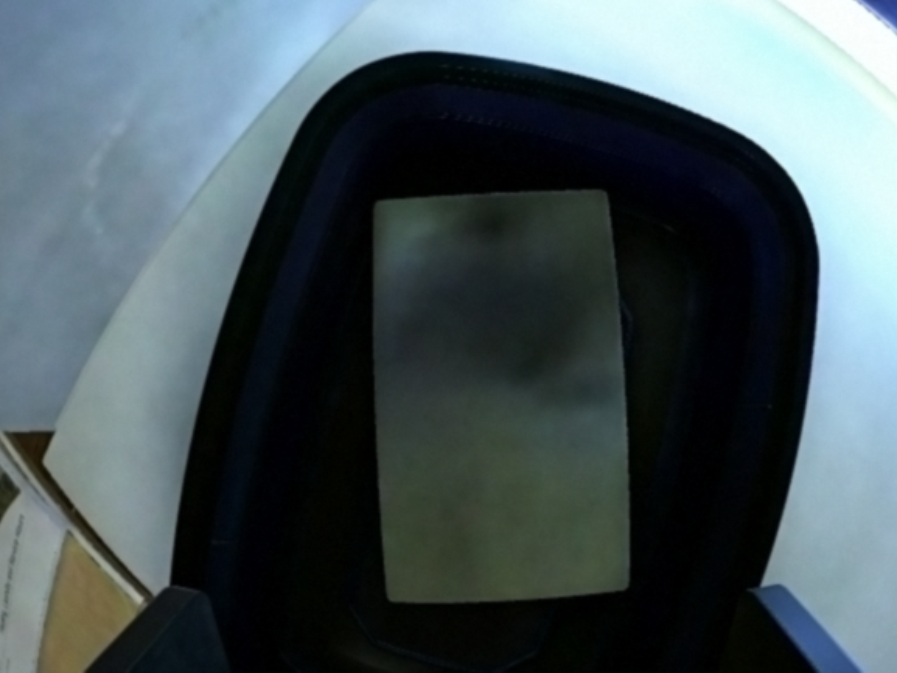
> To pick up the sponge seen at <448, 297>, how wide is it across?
The span of the sponge seen at <448, 297> from edge to edge is 0.066 m.
